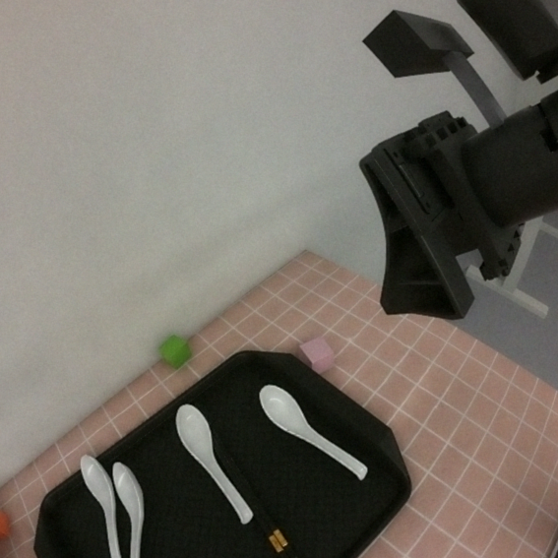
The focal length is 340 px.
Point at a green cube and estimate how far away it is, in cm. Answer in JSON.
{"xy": [173, 352], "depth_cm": 47.8}
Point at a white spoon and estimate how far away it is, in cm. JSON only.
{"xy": [89, 465], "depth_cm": 38.1}
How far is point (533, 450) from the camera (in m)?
0.309
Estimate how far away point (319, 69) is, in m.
0.441
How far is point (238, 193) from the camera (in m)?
0.469
